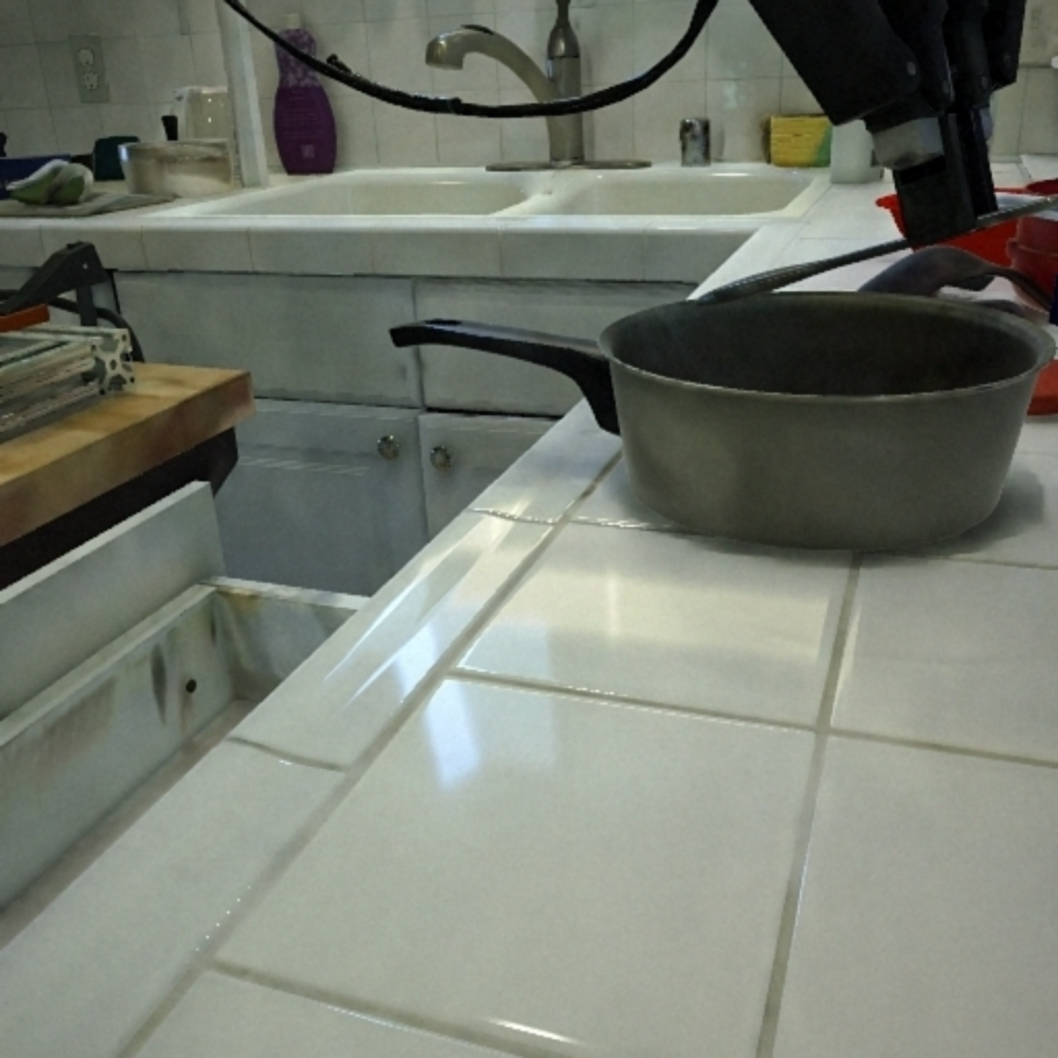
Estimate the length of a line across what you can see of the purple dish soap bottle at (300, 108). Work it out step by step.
True span ≈ 10.2 cm
Opposite edges: (272, 108), (332, 108)
Span in the image = 332 - 272 = 60 px
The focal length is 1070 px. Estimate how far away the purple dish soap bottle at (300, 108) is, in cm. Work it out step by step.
Depth = focal length × true span / span in the image = 1070 × 10.2 / 60 = 181.9 cm
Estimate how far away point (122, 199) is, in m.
1.500
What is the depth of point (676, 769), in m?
0.256
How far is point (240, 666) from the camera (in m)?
0.623
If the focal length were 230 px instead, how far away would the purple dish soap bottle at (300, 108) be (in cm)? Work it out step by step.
Depth = focal length × true span / span in the image = 230 × 10.2 / 60 = 39.1 cm
